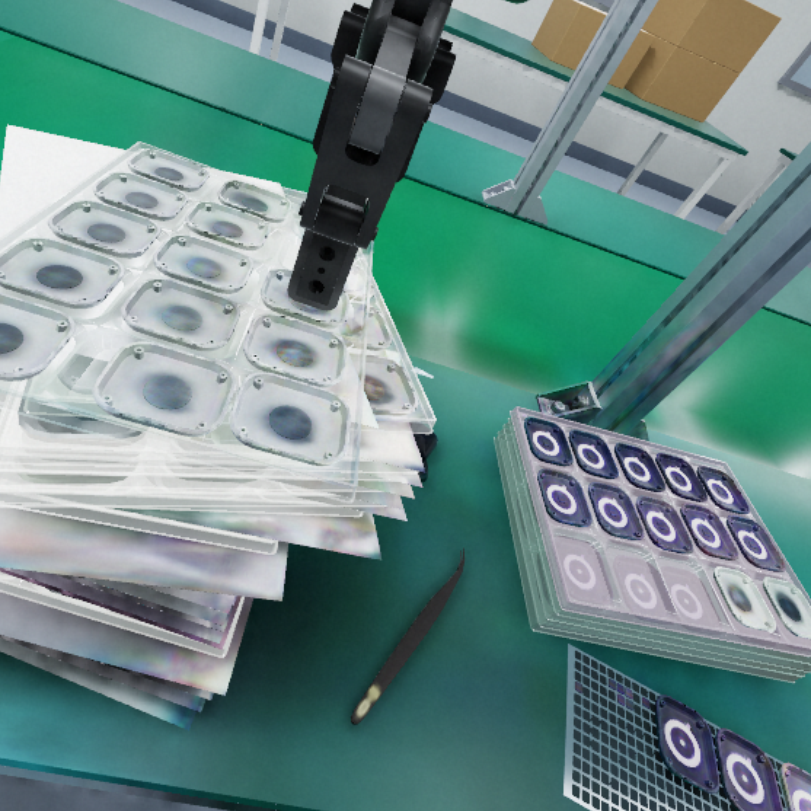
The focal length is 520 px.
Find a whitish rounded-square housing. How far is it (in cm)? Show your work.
Pixel: (162, 404)
Edge pixels: (103, 370), (228, 406)
Size in pixels = √((228 − 103)² + (406 − 370)²) = 130 px
True size ≈ 4.1 cm
Depth = focal length × true size ÷ size in pixels = 520 × 4.1 ÷ 130 = 16.4 cm
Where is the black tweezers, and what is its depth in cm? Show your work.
Pixel: (422, 628)
Edge pixels: (354, 724), (464, 561)
Size in pixels = √((464 − 354)² + (724 − 561)²) = 197 px
True size ≈ 12.3 cm
Depth = focal length × true size ÷ size in pixels = 520 × 12.3 ÷ 197 = 32.5 cm
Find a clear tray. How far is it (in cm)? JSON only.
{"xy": [524, 577], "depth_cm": 37.0}
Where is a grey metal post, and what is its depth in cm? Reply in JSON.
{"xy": [728, 291], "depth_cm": 39.9}
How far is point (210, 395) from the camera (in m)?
0.182
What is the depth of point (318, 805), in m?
0.247
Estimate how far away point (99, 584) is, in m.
0.224
